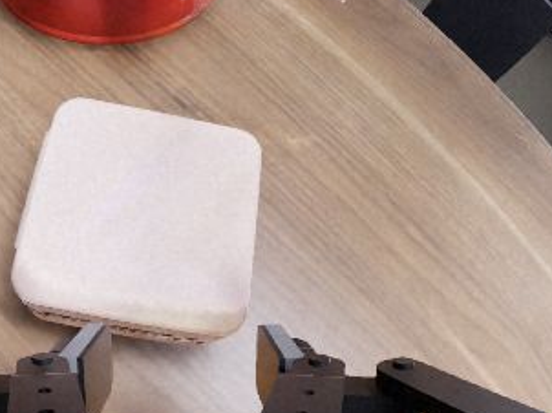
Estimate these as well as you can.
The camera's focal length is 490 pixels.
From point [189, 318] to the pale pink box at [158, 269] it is 2.3 centimetres.
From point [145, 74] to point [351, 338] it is 19.6 centimetres.
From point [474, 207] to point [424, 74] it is 11.0 centimetres.
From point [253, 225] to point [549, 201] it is 28.0 centimetres.
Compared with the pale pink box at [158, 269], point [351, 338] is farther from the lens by 7.4 centimetres.
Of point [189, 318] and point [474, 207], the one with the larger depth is point [474, 207].
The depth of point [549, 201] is 36.7 centimetres.
